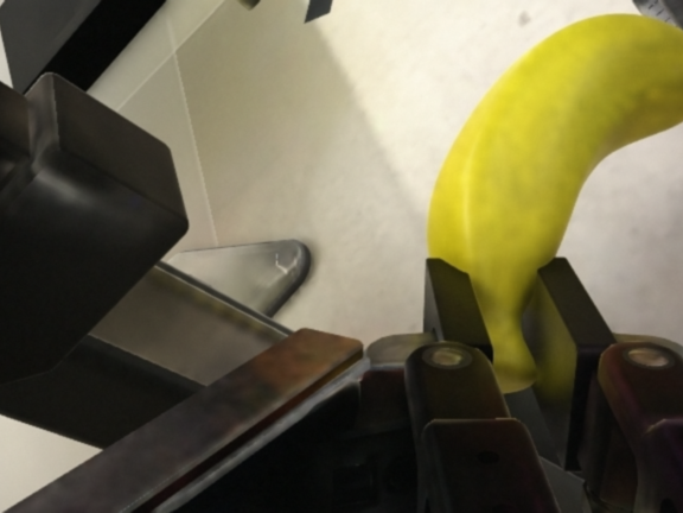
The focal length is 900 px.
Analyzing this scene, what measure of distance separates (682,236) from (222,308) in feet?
2.301

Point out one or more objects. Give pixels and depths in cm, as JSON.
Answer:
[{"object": "yellow toy banana", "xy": [605, 103], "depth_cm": 17.1}]

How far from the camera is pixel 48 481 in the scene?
50.91 inches

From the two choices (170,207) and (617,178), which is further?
(617,178)

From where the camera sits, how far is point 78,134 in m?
0.133

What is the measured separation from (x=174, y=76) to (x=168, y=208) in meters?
1.488

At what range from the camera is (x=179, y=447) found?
0.097m

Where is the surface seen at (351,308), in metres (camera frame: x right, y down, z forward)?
(0.011, 0.059, 1.030)

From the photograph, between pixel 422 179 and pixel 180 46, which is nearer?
pixel 422 179

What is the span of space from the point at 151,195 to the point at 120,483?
5.7 cm

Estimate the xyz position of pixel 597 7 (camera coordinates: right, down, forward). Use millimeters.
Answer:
(275, -267, 977)

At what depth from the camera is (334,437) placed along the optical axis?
0.115 metres

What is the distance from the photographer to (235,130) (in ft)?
4.470

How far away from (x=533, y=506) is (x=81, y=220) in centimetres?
8.0

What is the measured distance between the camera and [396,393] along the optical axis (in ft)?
0.413

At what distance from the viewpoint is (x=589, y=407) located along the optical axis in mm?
132

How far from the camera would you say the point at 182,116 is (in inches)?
58.73

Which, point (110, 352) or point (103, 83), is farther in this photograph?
point (103, 83)
